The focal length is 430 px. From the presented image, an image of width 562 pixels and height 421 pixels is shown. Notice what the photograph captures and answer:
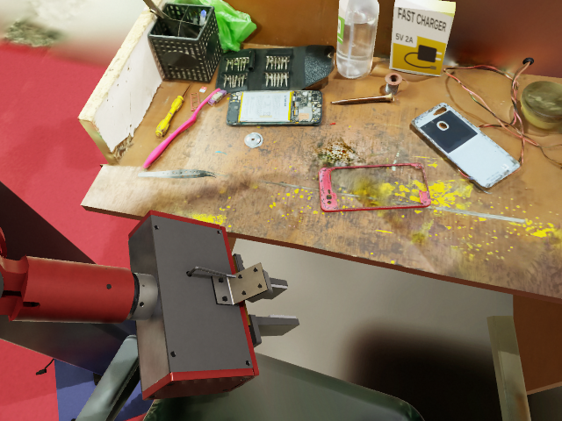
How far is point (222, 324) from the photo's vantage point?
1.180ft

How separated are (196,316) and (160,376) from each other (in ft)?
0.174

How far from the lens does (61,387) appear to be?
1.209m

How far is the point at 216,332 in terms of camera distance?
351 millimetres

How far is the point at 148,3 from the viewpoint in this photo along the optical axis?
2.265 ft

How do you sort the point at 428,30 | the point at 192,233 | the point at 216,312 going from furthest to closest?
the point at 428,30, the point at 192,233, the point at 216,312

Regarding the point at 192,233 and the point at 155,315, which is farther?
the point at 192,233

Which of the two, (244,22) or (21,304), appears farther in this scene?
(244,22)

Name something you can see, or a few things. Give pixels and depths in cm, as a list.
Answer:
- charger box (424, 45): 67.4 cm
- phone back cover (479, 153): 63.8 cm
- black mesh pen holder (199, 60): 71.4 cm
- black screwdriver bit wallet (264, 65): 76.6 cm
- clear spray bottle (349, 53): 69.3 cm
- opened black phone (300, 115): 69.8 cm

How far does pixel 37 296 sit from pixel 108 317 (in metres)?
0.054

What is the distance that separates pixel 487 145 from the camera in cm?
64.3

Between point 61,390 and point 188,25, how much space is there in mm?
1055

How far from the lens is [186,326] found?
335 mm

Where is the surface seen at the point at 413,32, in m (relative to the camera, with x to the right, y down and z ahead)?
(0.202, -0.271, 0.657)

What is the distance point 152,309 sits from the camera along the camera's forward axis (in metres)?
0.337

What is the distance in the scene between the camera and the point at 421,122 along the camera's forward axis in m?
0.673

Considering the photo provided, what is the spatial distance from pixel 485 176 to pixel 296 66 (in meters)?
0.363

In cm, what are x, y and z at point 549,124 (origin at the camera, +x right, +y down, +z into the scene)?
(40.1, -12.8, 64.4)
